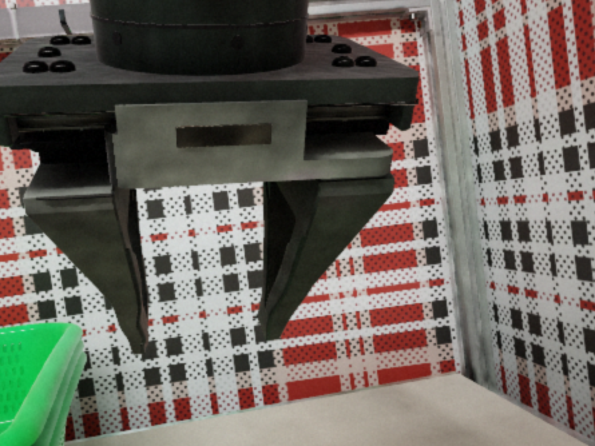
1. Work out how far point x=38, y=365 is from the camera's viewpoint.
Approximately 518 mm.
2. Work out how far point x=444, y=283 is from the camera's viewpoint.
Approximately 682 mm.
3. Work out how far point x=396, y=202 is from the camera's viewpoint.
Approximately 672 mm.
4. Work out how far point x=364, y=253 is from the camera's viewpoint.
Approximately 667 mm.
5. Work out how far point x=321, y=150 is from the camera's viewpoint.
Approximately 134 mm.
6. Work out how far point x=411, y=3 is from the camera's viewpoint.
Approximately 632 mm.
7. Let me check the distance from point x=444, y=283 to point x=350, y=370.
Approximately 163 mm.
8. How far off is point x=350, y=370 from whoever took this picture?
Approximately 667 mm.
